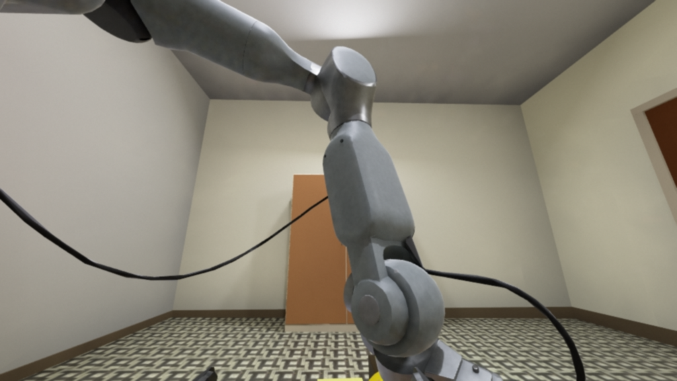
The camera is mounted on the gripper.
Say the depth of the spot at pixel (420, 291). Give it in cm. 21.1 cm
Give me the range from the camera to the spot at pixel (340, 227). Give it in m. 0.267 m
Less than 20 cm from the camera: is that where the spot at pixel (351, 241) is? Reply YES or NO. NO
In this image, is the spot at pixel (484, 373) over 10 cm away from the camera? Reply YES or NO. YES
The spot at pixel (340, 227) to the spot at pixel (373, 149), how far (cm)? 11.8 cm
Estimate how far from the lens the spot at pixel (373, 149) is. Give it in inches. 12.0 in
